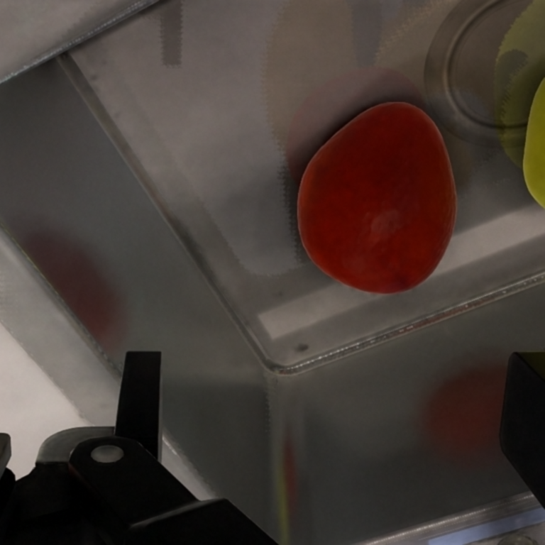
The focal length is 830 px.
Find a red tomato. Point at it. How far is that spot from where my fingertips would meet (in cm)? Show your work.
Where the fingertips would meet: pixel (325, 373), depth ~ 17.0 cm
Red tomato: pixel (393, 213), depth ~ 20.2 cm
Ahead = object depth - fingertip depth = 20.2 - 17.0 = 3.2 cm
Right of the fingertips ~ 2.2 cm
Down from the fingertips ~ -3.5 cm
Total distance = sqrt(ahead**2 + right**2 + down**2) = sqrt(3.2**2 + 2.2**2 + (-3.5)**2) = 5.2 cm
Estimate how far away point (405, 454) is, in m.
0.24
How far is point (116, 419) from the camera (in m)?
0.13
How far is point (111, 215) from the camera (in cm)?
21.5
